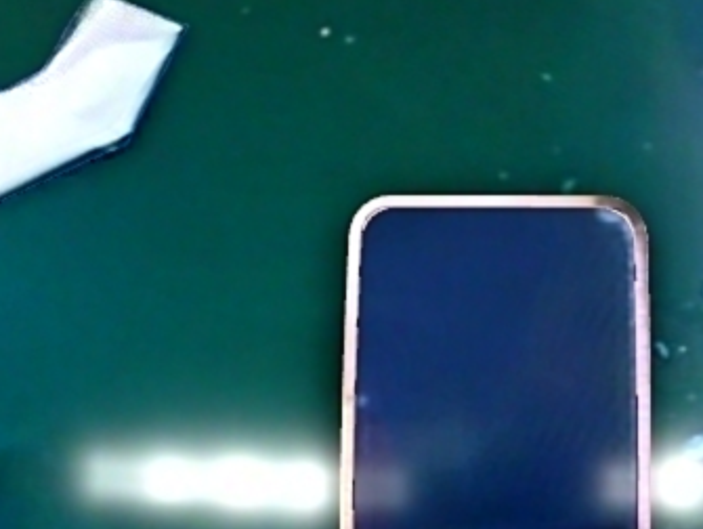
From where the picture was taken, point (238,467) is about 0.224 m away.
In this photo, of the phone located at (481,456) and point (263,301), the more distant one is point (263,301).
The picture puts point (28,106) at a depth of 0.259 m.
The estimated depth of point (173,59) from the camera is 0.255 m.
